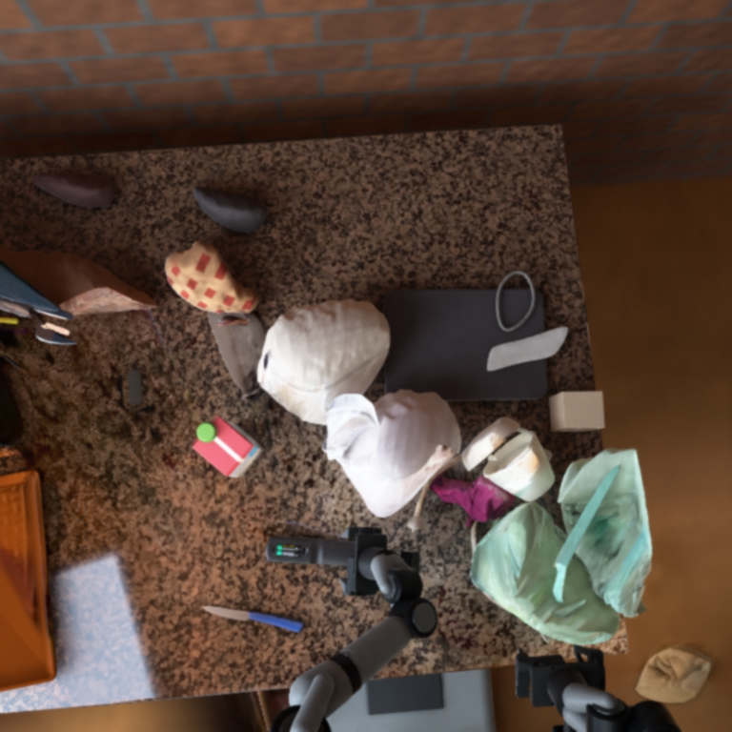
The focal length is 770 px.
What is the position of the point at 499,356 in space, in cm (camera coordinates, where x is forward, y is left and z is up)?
(155.4, -27.1, 1.8)

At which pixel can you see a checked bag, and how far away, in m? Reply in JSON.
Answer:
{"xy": [194, 277], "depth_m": 1.491}

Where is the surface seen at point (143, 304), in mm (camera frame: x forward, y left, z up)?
(1529, 444, 123)

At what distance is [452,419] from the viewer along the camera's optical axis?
1.459 metres

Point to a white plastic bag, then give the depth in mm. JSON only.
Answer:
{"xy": [386, 450], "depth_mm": 1350}

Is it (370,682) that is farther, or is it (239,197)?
(370,682)

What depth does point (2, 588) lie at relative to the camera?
1483 mm

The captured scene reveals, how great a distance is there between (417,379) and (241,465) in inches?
15.69

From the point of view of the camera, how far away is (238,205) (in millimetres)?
1537

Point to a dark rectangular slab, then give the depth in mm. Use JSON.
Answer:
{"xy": [446, 321], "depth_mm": 1568}

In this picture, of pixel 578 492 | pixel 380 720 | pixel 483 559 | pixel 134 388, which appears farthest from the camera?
pixel 380 720

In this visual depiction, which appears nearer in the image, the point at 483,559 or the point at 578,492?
the point at 578,492

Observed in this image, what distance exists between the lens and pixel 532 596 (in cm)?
131.0

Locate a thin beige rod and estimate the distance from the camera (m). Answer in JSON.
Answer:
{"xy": [415, 520], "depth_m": 1.485}

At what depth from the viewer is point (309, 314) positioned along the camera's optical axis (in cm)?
144.2

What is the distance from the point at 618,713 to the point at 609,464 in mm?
462

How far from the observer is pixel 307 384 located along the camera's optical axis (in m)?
1.402

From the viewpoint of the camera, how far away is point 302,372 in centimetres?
139.6

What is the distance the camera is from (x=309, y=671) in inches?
45.01

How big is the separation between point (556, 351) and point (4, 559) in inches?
45.89

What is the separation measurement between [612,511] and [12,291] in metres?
1.169

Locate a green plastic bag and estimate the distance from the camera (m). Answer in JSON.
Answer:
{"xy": [561, 570], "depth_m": 1.319}
